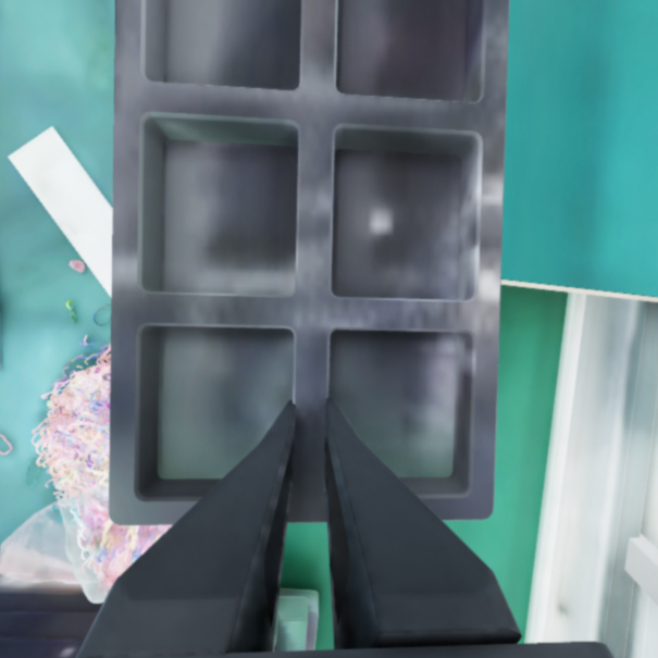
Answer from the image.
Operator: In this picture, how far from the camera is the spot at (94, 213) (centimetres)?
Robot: 30.6
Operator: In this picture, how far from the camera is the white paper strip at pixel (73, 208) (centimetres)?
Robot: 30.5
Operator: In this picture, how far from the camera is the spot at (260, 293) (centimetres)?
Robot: 11.8
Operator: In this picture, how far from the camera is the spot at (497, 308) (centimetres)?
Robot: 11.0
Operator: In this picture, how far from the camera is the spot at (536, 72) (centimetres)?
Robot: 19.4
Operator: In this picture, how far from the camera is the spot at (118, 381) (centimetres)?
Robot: 10.1
